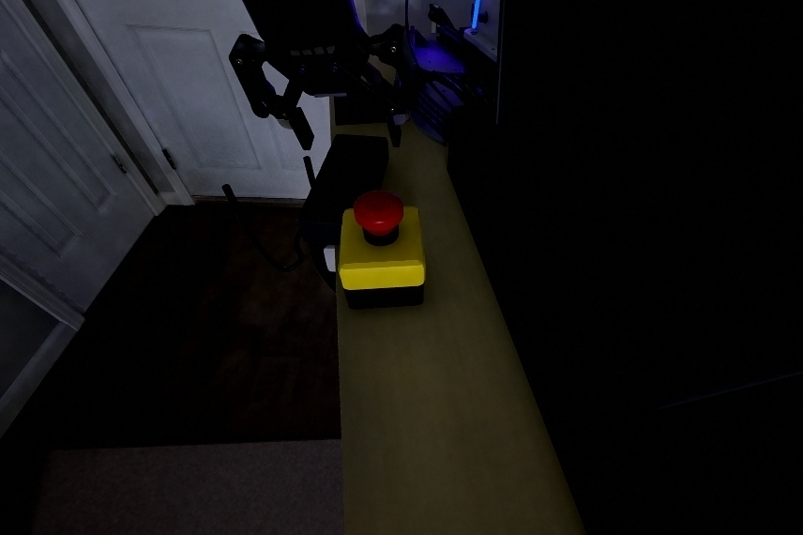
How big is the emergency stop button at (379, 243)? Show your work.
Physical size ≈ 10.0 cm
Opposite edges: (376, 190), (384, 307)
Size in pixels = √((384 - 376)² + (307 - 190)²) = 117 px
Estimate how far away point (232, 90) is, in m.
1.511
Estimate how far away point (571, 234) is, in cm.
24.2
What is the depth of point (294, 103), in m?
0.315
